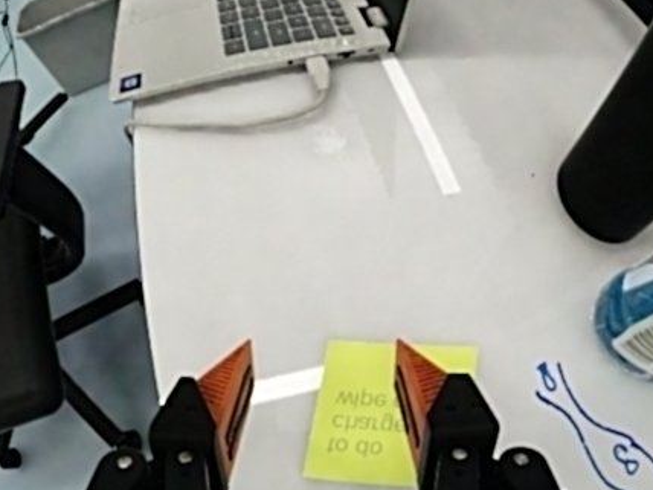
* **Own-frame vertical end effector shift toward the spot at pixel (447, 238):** Up
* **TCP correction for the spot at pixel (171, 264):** 9.2 centimetres left and 2.3 centimetres up
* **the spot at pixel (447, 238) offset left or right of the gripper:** 7.5 centimetres right
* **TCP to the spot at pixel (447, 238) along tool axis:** 8.4 centimetres
